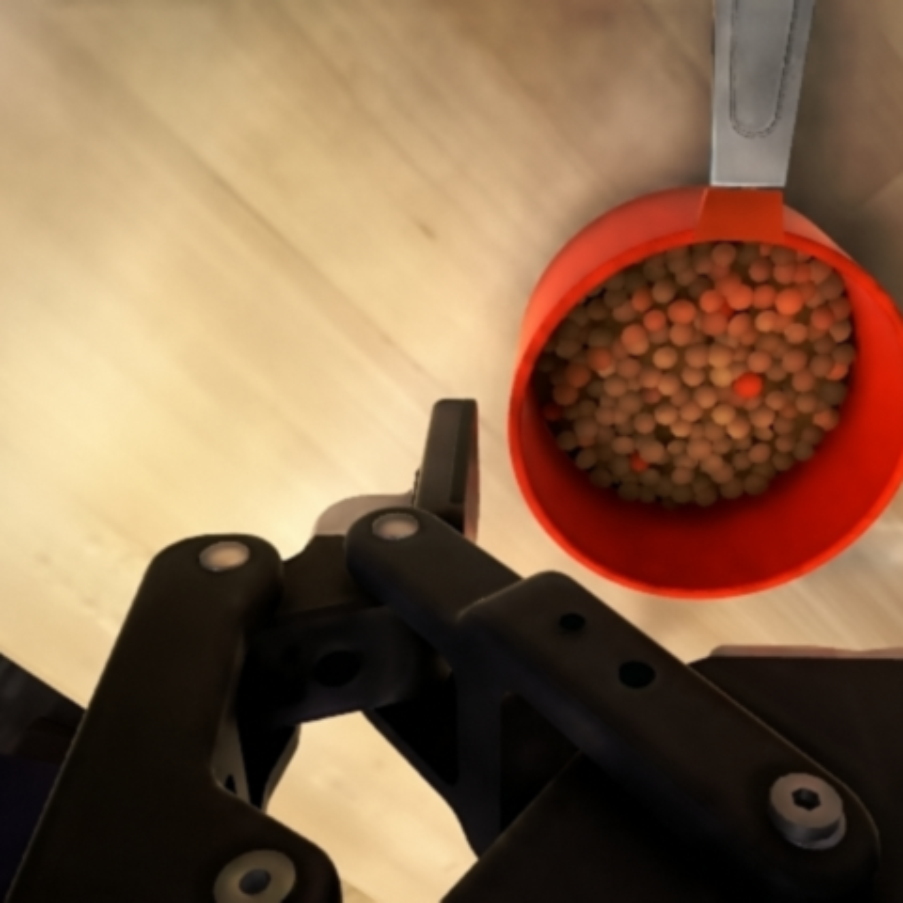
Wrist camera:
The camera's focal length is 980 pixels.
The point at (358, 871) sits 7 in from the gripper's fingertips.
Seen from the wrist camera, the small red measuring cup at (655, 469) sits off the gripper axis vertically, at 1 in down.
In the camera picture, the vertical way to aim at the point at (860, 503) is down.
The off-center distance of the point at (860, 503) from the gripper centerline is 1 in right.
